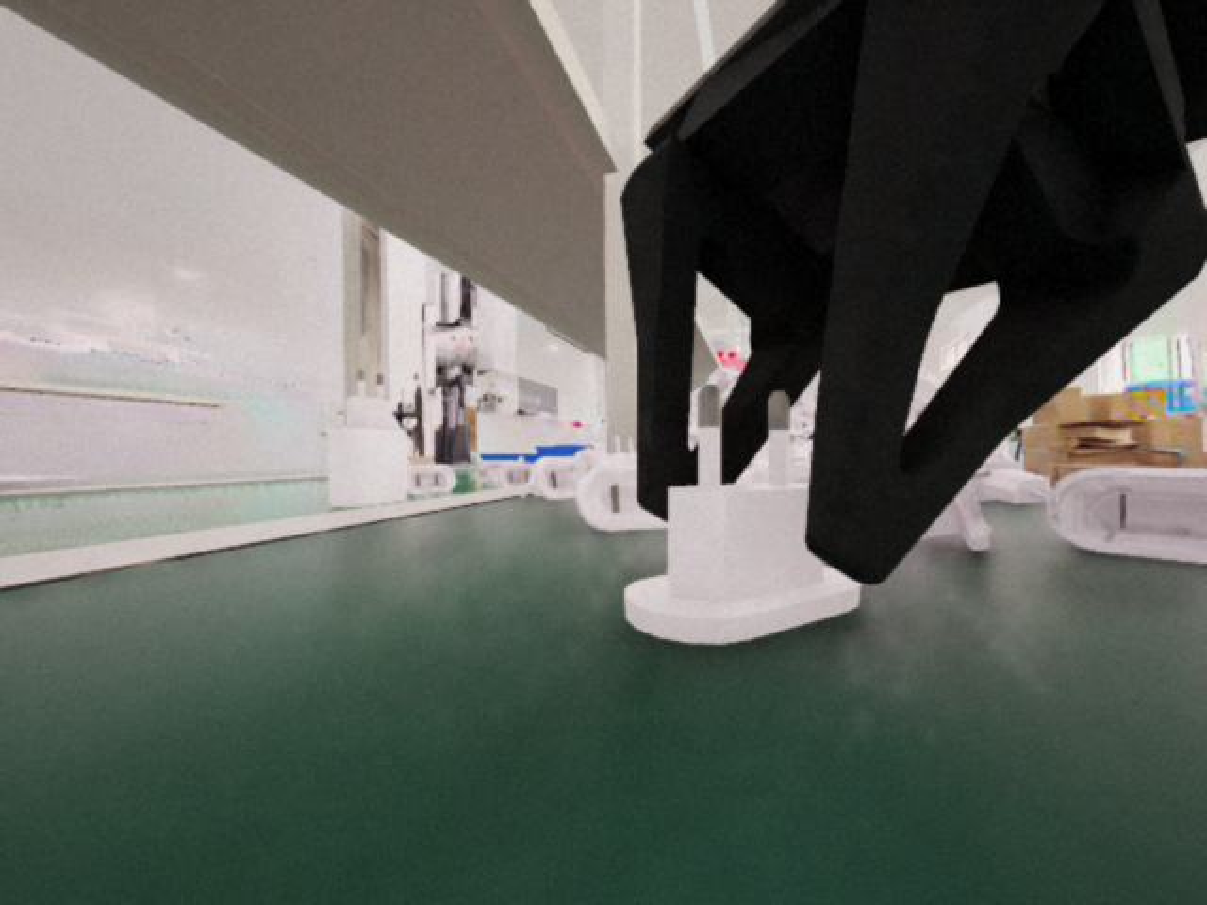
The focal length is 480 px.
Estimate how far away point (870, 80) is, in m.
0.06
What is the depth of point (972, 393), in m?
0.07
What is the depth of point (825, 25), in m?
0.07
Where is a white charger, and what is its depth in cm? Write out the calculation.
Pixel: (370, 472)
Edge pixels: (330, 467), (406, 467)
Span in the image = 406 - 330 = 76 px
Actual span ≈ 4.6 cm
Depth = focal length * actual span / span in the image = 480 * 4.6 / 76 = 29.1 cm
